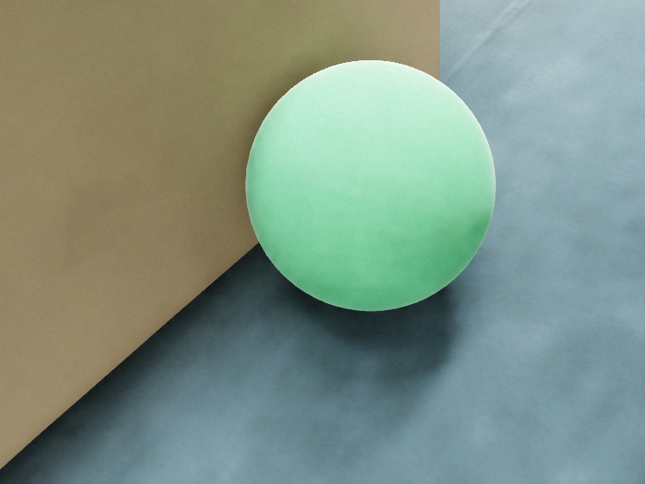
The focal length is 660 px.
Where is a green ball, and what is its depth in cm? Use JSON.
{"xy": [383, 233], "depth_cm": 14.2}
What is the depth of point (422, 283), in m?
0.15
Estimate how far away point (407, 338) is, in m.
0.18
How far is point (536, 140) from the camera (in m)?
0.23
